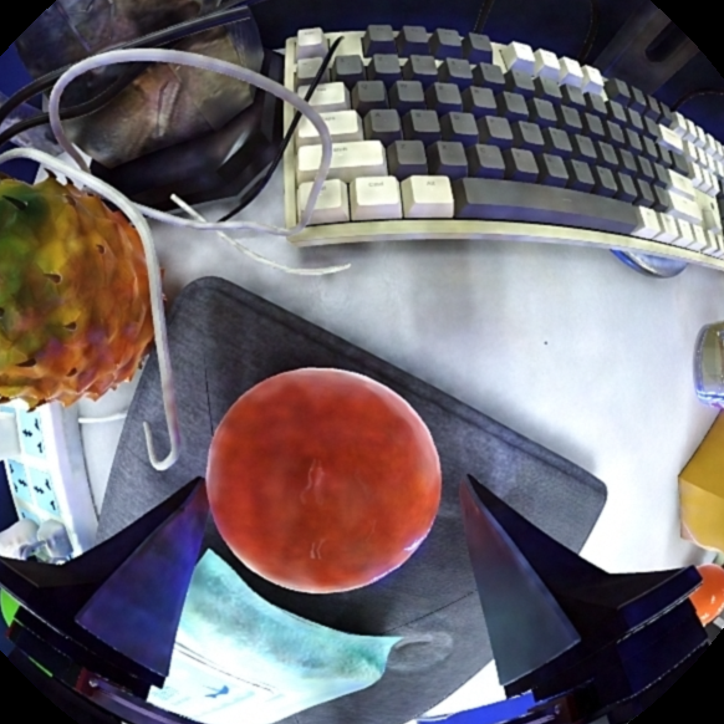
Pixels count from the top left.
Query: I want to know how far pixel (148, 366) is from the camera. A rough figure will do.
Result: 5 inches
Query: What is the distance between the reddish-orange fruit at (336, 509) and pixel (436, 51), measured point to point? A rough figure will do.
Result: 8 inches
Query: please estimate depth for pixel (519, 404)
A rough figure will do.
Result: 6 inches
